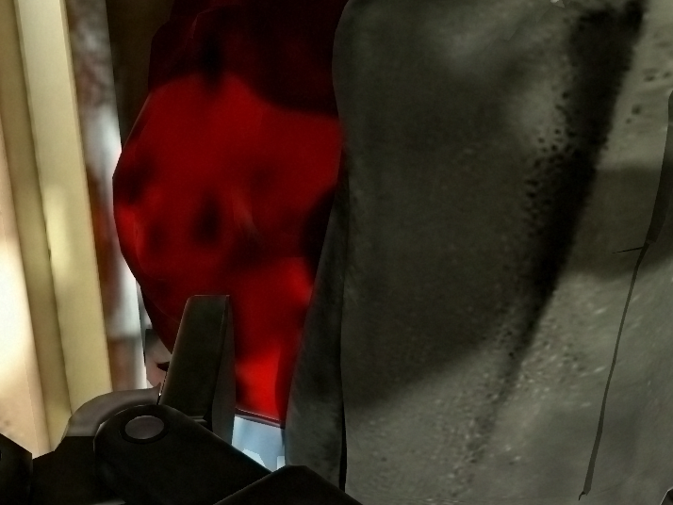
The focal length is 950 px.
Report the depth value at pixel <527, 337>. 24.1 centimeters.
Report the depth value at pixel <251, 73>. 29.6 centimeters.
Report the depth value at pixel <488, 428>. 25.6 centimeters.
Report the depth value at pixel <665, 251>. 24.3 centimeters.
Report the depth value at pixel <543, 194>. 22.2 centimeters.
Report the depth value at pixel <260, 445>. 35.1 centimeters.
